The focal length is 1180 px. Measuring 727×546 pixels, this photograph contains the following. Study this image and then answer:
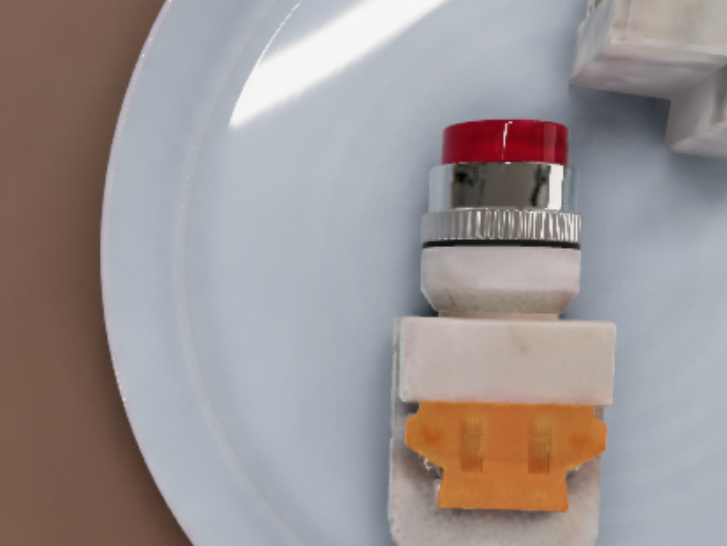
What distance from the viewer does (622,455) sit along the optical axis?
0.234 meters

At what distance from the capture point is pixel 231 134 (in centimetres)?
23.5

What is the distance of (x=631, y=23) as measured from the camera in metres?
0.199

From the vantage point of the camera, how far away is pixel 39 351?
23.7cm

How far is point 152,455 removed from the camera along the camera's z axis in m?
0.215

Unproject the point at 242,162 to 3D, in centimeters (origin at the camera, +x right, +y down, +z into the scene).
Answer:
(-2.4, -2.1, 23.5)

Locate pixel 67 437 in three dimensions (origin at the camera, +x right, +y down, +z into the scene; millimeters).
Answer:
(-61, 34, 237)

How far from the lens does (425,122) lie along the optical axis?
23.5 cm

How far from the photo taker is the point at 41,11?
239 millimetres

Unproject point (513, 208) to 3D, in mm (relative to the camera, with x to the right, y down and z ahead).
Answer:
(25, -11, 207)

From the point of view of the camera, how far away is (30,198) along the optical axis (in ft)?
0.781

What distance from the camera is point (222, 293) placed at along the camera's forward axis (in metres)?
0.234
